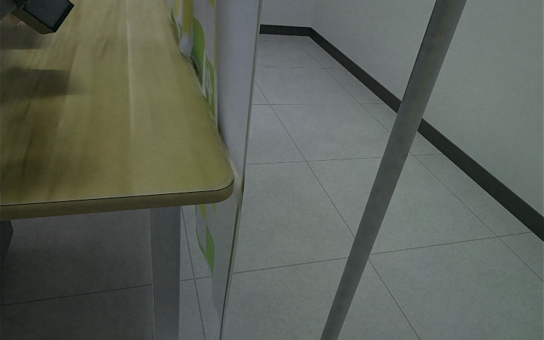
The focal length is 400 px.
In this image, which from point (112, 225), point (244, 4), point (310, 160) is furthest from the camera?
point (310, 160)

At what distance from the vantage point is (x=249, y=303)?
46.76 inches

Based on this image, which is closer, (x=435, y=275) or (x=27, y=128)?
(x=27, y=128)

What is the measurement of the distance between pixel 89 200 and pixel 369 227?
283 millimetres

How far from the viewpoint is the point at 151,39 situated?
0.762 metres

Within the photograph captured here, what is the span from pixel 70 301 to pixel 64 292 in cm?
3.8

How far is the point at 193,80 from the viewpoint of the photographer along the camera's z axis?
62.9 centimetres

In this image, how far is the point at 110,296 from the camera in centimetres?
114.4

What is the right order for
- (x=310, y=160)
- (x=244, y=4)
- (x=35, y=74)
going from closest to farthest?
1. (x=244, y=4)
2. (x=35, y=74)
3. (x=310, y=160)

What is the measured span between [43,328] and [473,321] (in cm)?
122.9

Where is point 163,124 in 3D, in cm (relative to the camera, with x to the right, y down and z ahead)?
(-13.5, -5.7, 50.4)

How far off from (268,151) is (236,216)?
1.460 meters

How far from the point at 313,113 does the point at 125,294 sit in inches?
59.25

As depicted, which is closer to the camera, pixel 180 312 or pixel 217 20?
pixel 217 20

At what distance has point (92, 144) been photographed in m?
0.445

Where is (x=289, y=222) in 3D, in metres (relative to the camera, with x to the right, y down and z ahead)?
(0.065, 0.195, 1.512)

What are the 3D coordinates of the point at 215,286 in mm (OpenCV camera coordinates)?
(-87, 180, 622)

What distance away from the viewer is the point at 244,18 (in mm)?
373

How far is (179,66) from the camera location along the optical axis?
0.667 meters

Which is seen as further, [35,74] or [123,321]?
[123,321]

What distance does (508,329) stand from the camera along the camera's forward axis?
48.68 inches

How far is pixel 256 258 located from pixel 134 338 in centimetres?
44.5

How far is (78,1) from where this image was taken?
2.971ft
